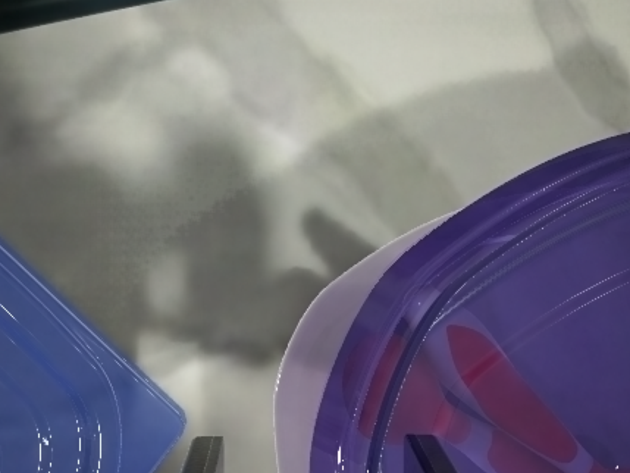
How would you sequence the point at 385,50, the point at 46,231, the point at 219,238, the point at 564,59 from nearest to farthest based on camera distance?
the point at 46,231
the point at 219,238
the point at 385,50
the point at 564,59

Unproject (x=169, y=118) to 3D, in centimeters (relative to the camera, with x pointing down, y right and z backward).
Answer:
(-2.8, -3.4, -20.0)

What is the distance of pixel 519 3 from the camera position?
26.2 cm

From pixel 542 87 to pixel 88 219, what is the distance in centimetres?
15.1

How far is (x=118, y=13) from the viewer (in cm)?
19.2

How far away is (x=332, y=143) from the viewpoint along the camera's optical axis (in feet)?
0.744

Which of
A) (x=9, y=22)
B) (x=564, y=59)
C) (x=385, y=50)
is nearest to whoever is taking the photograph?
(x=9, y=22)

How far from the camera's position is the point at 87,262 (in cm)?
19.1

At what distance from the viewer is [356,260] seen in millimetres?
234

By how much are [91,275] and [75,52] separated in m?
0.050

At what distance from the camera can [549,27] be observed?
0.885ft

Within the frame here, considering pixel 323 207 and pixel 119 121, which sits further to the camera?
pixel 323 207

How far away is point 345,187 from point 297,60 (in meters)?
0.036

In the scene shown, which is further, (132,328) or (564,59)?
(564,59)

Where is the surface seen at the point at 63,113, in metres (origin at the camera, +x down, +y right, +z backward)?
(-0.027, -0.055, -0.186)

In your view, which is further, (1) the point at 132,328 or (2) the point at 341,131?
(2) the point at 341,131

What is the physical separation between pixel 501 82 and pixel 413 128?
37 mm

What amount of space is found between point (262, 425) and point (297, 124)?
0.259ft

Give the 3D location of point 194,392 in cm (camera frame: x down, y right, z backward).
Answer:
(3.9, -3.0, -20.8)

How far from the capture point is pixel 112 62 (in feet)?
0.629

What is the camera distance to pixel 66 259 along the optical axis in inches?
7.42

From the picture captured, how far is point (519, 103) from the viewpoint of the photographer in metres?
0.264

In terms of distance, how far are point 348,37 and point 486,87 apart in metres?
0.052
